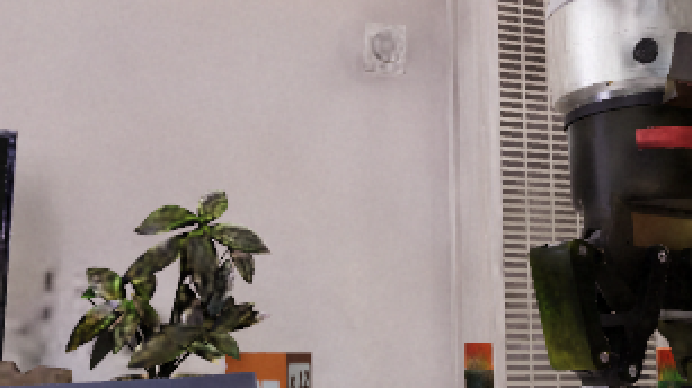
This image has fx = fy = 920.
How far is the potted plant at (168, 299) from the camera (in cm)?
129.3
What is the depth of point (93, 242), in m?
1.61
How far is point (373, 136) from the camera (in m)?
1.80
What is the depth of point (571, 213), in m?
1.76
